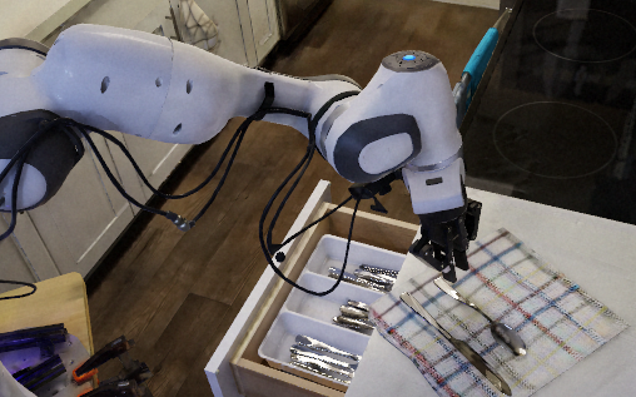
- How much farther off is pixel (248, 216) than the drawer seen at (230, 360) in millimetres? Just the number.
= 1384
- I need to know which of pixel (248, 363) and pixel (212, 33) is farther from the camera.
= pixel (212, 33)
- please estimate depth for the checkered dish towel seen at (532, 287)
I need it in millimetres. Just the number.
= 1076
